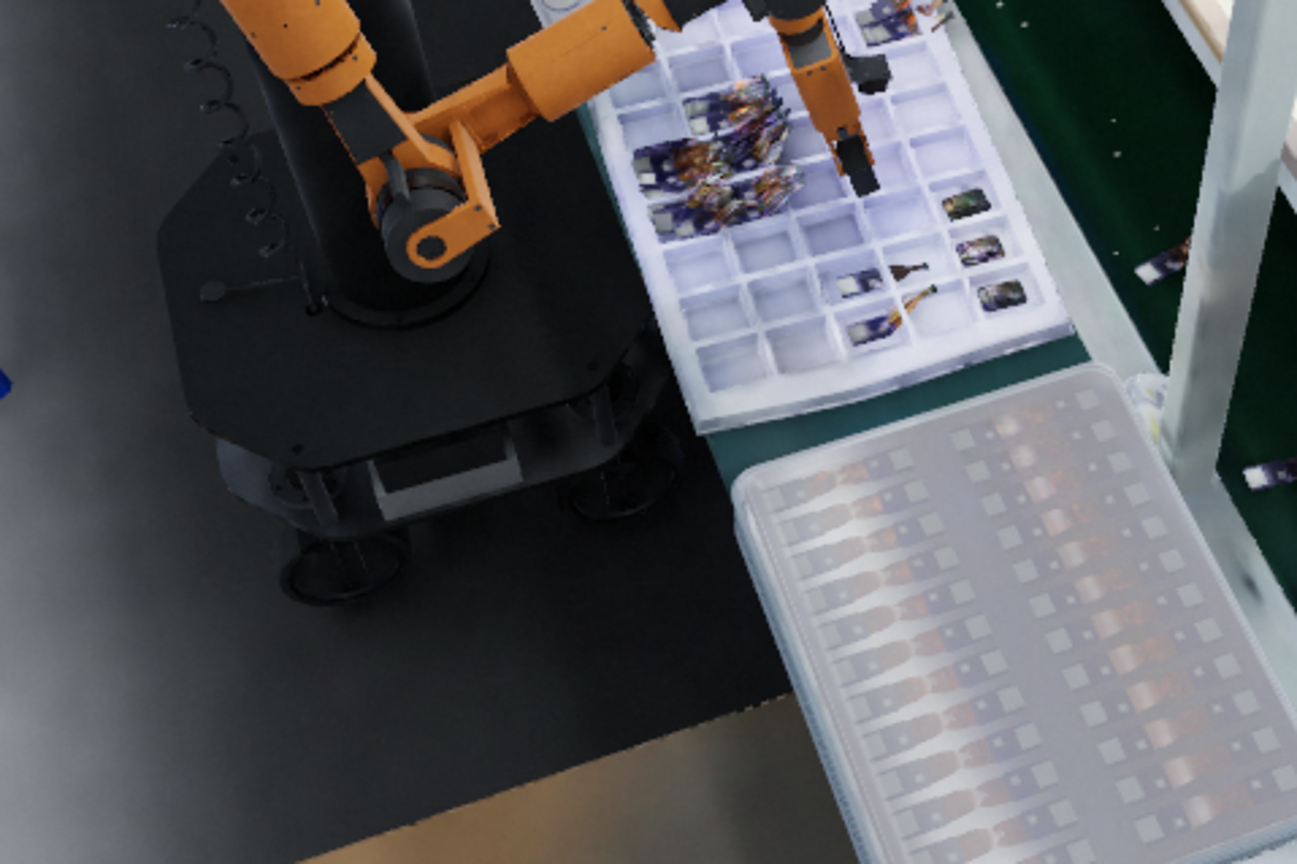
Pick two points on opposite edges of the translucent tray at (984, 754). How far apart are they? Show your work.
True size ~ 31.6 cm
Edges: (823, 723), (1220, 569)
Size in pixels = sqrt((1220 - 823)**2 + (723 - 569)**2) = 426 px
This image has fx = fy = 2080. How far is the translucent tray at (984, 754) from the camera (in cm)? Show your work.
Depth = focal length * true size / size in pixels = 2080 * 31.6 / 426 = 154.3 cm
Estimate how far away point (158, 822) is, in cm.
232.1
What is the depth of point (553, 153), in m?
2.337
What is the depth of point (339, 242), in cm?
211.3
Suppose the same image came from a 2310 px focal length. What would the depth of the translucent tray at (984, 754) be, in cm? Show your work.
Depth = focal length * true size / size in pixels = 2310 * 31.6 / 426 = 171.4 cm
